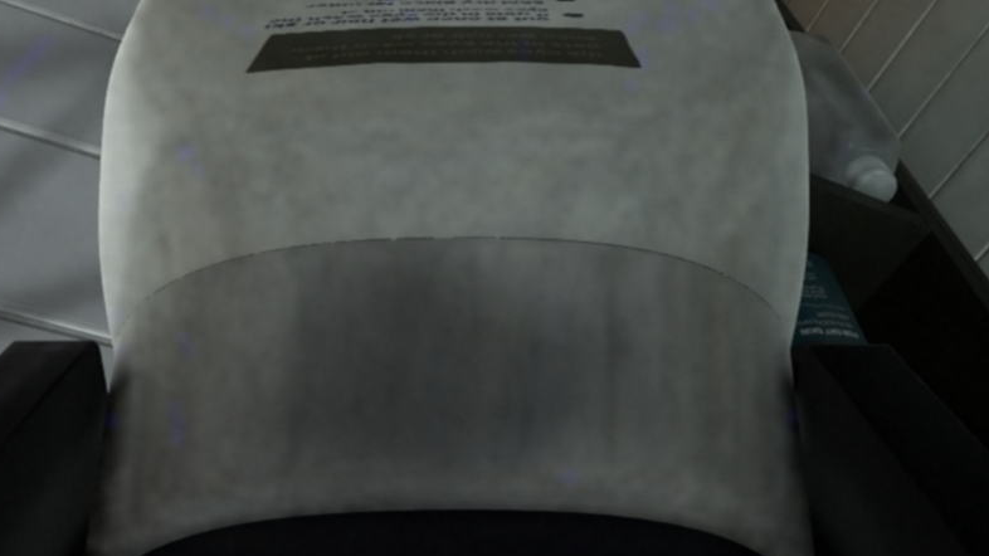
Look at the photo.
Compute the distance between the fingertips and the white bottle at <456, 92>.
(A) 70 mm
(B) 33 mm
(B)
